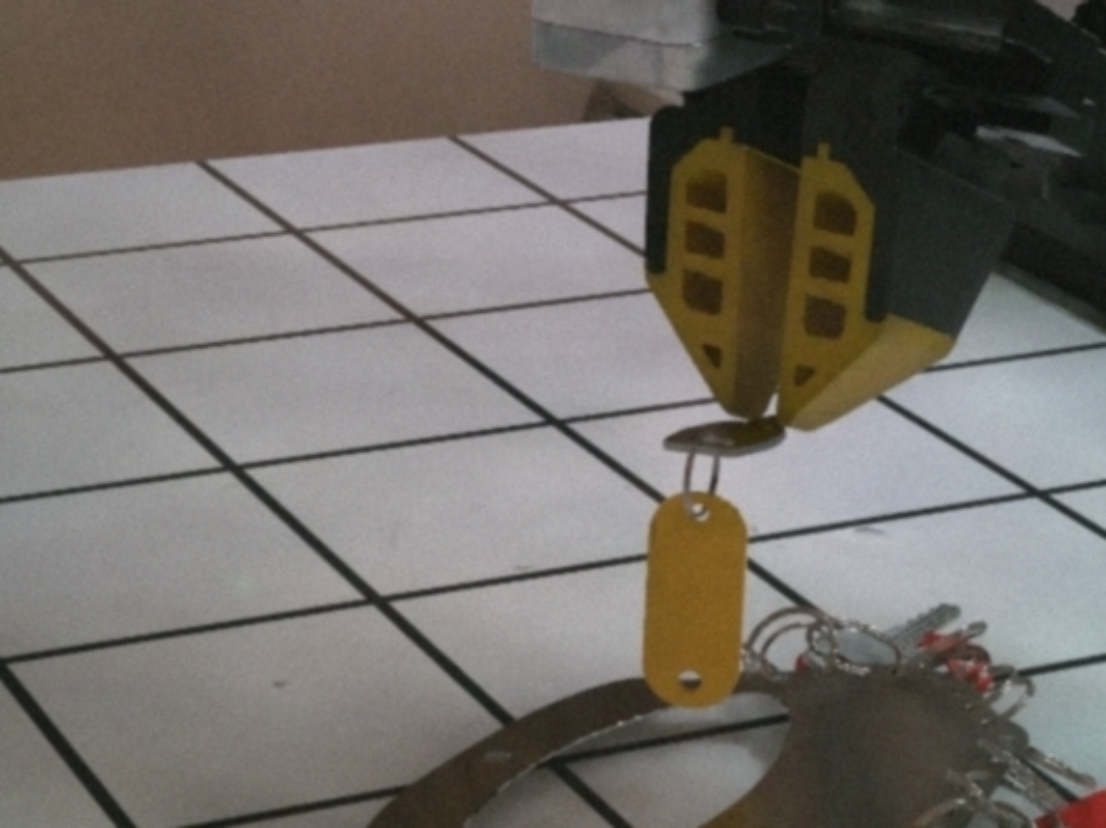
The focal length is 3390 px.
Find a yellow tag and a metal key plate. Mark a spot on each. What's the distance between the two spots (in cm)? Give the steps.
Yellow tag: pixel (689, 640), depth ~ 75.0 cm
Metal key plate: pixel (843, 723), depth ~ 76.5 cm
Gap in the image plane ~ 4.1 cm
Depth gap = 76.5 - 75.0 = 1.5 cm
Distance = sqrt(gap in the image plane**2 + depth gap**2) = sqrt(4.1**2 + 1.5**2) = 4.4 cm
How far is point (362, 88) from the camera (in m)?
1.345
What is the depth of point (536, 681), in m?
0.814
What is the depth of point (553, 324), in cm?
106.6
